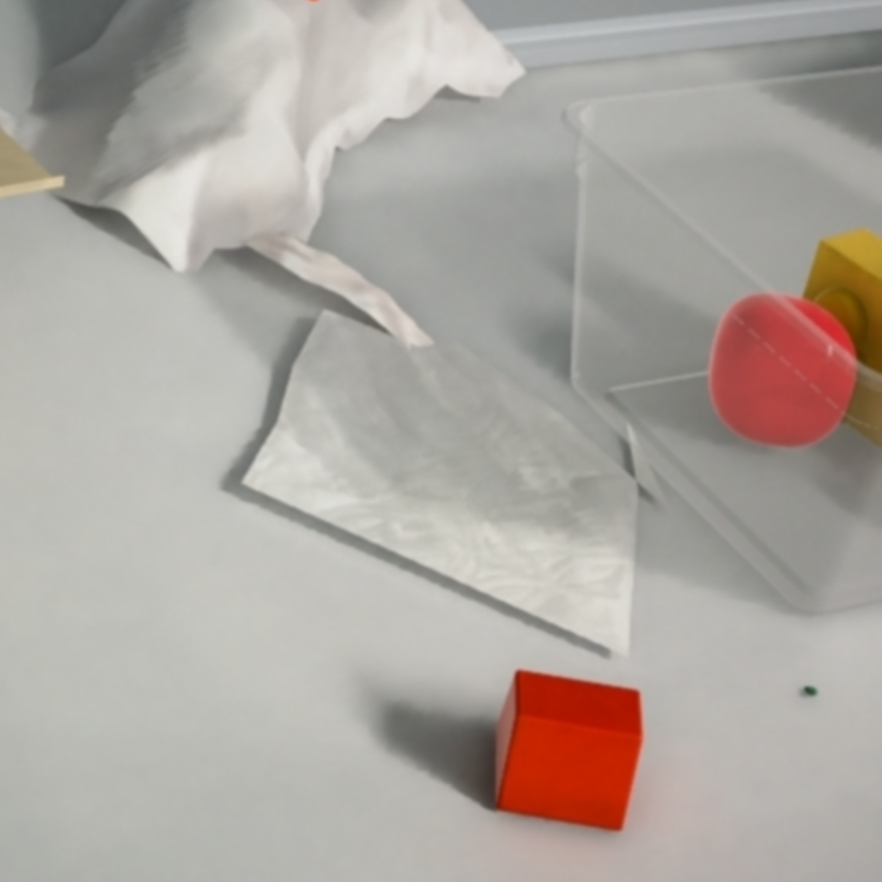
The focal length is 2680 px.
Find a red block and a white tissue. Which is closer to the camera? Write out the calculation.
Red block: at (558, 723), depth ≈ 81.7 cm
White tissue: at (505, 469), depth ≈ 98.2 cm
Compare the depths: 81.7 < 98.2
Closer to the camera: red block
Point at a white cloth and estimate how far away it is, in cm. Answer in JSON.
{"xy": [213, 81], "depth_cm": 111.3}
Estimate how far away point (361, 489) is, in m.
0.96
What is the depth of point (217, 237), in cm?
107.8
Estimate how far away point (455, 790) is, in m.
0.83
